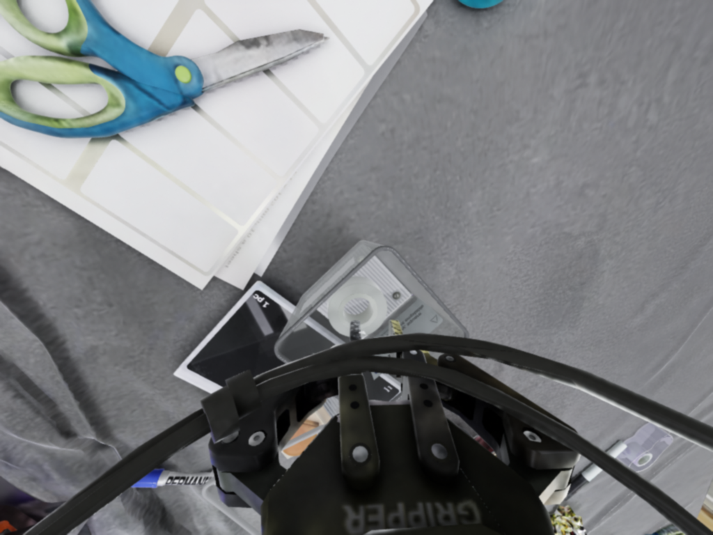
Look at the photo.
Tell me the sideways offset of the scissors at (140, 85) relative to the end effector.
14.7 centimeters to the left
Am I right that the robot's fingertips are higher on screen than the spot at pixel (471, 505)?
yes
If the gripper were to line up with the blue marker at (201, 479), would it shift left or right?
left
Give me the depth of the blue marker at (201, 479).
25.6 centimeters
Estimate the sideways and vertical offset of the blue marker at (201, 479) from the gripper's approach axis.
18.6 centimeters to the left, then 20.1 centimeters down
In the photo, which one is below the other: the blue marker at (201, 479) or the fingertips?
the blue marker at (201, 479)
